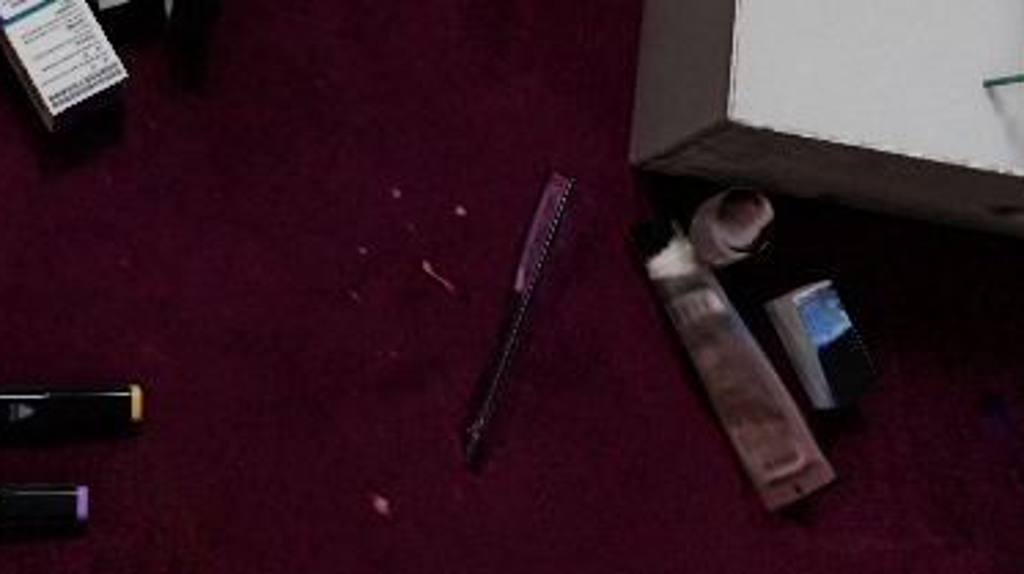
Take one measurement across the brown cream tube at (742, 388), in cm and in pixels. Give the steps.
Physical size ≈ 12.8 cm
Opposite edges: (642, 222), (807, 496)
Size in the image = √((807 − 642)² + (496 − 222)²) = 320 px
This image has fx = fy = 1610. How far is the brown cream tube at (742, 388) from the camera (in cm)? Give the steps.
Distance = focal length × physical size / size in the image = 1610 × 12.8 / 320 = 64.4 cm
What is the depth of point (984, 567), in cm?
67.4
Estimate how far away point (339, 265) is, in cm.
65.8
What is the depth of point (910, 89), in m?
0.722
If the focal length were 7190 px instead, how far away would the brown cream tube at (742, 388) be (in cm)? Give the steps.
Distance = focal length × physical size / size in the image = 7190 × 12.8 / 320 = 287.6 cm
